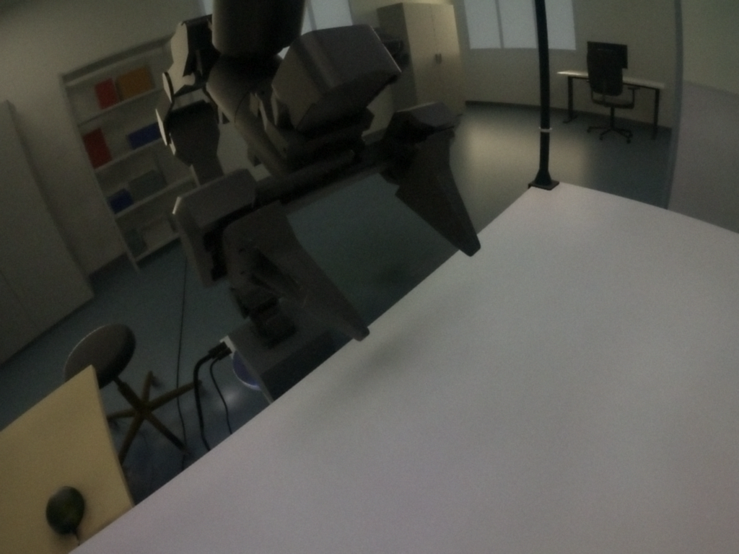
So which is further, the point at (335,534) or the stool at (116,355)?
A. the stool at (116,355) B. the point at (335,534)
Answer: A
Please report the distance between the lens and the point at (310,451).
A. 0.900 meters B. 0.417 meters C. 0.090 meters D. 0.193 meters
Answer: B
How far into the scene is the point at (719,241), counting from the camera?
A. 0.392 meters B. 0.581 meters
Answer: B
